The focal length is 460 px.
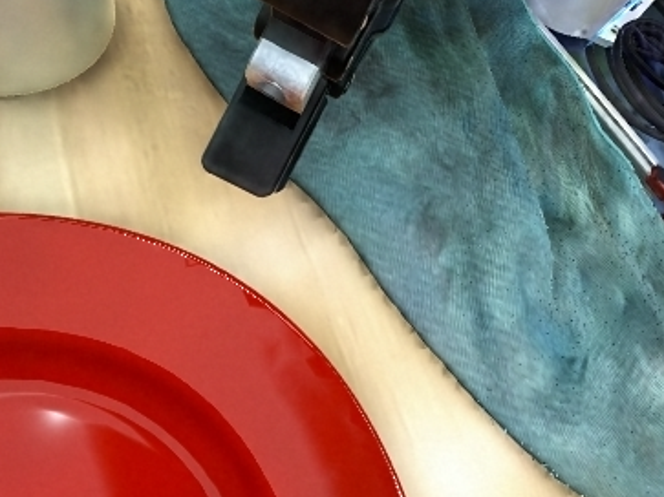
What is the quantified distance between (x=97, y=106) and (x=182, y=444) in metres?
0.13

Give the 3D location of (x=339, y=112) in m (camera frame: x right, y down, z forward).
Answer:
(0.004, -0.063, 0.205)

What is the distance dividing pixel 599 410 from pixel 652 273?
0.08 metres

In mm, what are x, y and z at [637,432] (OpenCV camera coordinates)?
(123, 72, 195)

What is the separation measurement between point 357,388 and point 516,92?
17.3 cm

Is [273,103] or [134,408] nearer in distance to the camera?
[273,103]

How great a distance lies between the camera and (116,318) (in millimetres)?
153

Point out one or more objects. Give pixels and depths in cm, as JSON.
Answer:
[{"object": "blue cloth", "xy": [549, 306], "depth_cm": 19.9}]

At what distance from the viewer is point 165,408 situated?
0.16 metres

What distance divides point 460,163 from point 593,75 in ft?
1.43

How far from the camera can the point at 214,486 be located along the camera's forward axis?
158 millimetres

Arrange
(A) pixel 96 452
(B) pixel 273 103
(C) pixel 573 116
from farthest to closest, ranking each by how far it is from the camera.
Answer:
(C) pixel 573 116
(A) pixel 96 452
(B) pixel 273 103

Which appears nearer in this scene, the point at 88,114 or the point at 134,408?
the point at 134,408

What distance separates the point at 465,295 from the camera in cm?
19.4

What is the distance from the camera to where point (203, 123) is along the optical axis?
196 mm

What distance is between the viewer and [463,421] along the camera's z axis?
0.19m

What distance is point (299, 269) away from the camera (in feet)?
0.62

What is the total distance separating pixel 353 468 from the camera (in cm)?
15.3
